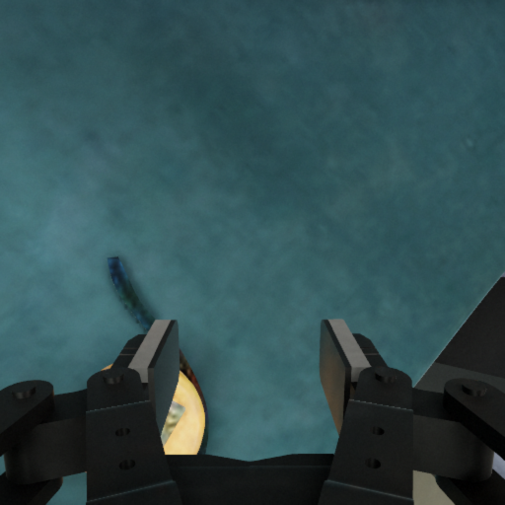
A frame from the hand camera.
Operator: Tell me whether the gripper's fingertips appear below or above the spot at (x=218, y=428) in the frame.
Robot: above
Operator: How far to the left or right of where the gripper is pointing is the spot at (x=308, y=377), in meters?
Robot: right 0.036
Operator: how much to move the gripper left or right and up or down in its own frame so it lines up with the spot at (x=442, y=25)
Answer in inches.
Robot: right 5.5, up 5.9
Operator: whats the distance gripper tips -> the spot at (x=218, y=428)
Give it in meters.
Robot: 0.134
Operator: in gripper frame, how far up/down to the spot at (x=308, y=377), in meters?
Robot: down 0.072
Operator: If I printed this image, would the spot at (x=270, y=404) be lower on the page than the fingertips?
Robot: yes
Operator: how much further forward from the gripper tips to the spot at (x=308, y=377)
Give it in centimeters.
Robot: 12.0
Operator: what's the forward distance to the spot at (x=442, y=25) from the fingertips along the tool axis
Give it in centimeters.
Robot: 22.1
